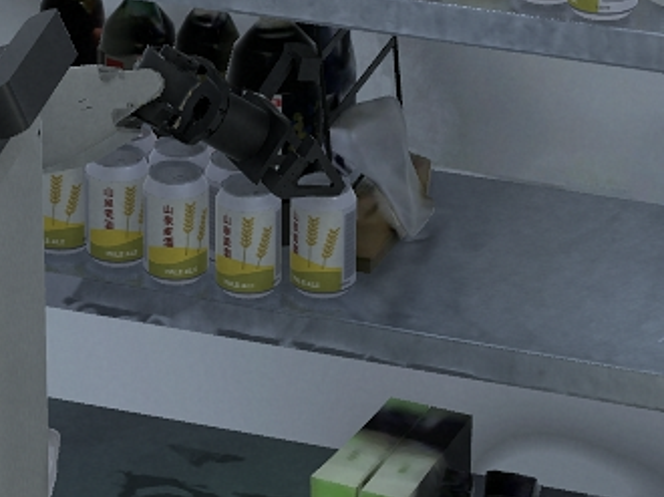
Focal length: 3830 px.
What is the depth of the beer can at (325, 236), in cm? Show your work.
Actual size ~ 6.7 cm
Edge pixels: (289, 236), (356, 236)
Size in the image = 356 - 289 = 67 px
Distance from the camera = focal length * actual size / size in the image = 3830 * 6.7 / 67 = 383.0 cm
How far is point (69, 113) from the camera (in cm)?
370.9
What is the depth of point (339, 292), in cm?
386.7
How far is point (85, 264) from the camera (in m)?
3.951
